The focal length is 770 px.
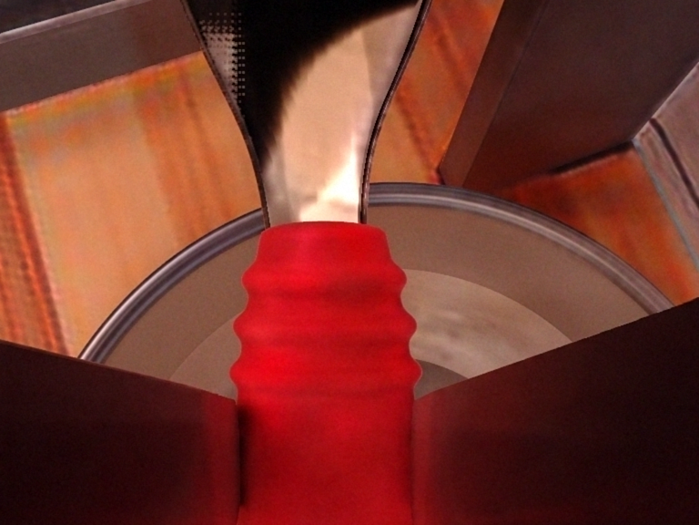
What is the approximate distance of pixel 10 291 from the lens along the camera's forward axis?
0.579 feet

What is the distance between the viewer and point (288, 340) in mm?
74

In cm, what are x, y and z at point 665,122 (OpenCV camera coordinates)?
(7.0, -3.1, 17.1)

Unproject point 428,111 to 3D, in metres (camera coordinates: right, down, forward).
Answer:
(0.019, -0.037, 0.190)

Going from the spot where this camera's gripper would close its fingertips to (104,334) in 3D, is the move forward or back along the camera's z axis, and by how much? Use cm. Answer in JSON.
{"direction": "forward", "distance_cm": 4.4}

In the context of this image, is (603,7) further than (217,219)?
No

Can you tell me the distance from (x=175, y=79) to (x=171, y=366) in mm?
80

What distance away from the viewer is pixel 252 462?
0.08 m

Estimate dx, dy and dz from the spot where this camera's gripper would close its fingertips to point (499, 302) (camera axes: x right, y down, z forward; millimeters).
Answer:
(34, -10, 78)

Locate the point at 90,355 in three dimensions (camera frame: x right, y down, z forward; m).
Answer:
(-0.041, 0.015, 0.123)

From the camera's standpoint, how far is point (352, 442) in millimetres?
77

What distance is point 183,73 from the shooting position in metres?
0.19

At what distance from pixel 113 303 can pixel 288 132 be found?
0.12m

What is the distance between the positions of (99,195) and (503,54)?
0.10m

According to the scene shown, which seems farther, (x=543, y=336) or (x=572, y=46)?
(x=543, y=336)

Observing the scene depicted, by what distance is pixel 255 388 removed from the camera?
0.08m

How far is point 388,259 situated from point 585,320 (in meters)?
0.08

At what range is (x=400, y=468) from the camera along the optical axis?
79mm

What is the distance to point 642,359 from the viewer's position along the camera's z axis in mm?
21

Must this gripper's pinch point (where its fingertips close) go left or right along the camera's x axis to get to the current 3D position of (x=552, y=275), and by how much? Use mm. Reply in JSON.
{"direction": "right", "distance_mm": 40}

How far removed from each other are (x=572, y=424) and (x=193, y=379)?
13.7cm

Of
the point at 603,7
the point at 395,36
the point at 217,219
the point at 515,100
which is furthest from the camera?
the point at 217,219

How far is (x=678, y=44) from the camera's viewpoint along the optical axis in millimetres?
140

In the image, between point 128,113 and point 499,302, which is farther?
point 128,113

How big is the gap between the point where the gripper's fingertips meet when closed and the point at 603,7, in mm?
76

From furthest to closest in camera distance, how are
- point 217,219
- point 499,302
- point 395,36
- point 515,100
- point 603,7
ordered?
1. point 217,219
2. point 499,302
3. point 515,100
4. point 603,7
5. point 395,36
